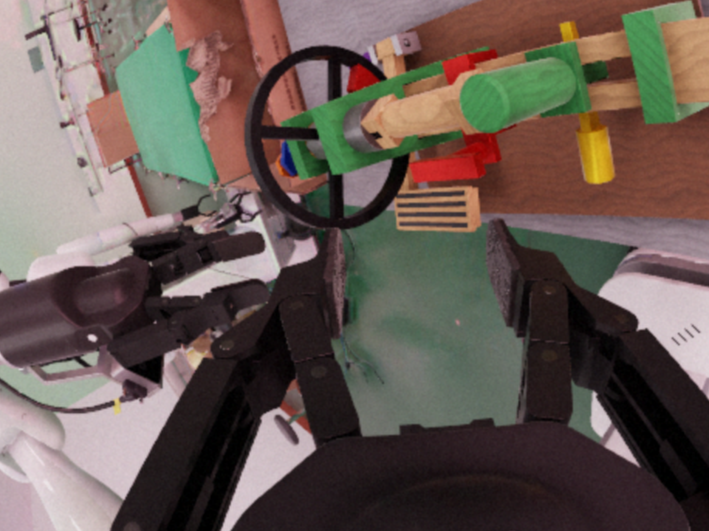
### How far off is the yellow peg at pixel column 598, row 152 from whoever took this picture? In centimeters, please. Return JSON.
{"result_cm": 19.7}

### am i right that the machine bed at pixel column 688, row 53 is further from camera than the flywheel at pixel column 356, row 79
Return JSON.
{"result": false}

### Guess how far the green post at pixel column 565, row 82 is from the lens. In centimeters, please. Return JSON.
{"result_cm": 16.0}

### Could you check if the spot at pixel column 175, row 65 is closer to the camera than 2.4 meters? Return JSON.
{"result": true}

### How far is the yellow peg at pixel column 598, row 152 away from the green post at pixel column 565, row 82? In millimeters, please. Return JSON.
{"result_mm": 54}

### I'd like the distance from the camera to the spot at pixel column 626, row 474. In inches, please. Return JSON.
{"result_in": 2.4}

